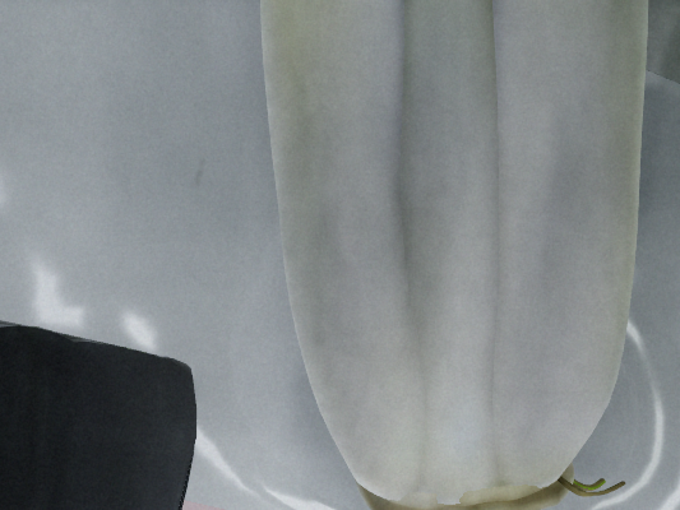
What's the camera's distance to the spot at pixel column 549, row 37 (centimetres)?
8.4 cm
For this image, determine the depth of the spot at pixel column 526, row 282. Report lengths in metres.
0.089 m
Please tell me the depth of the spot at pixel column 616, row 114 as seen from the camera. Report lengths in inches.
3.4 in
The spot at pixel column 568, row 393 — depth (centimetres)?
9.3 cm
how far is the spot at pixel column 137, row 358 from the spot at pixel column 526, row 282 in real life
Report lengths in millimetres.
50 mm
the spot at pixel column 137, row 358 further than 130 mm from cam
Nope
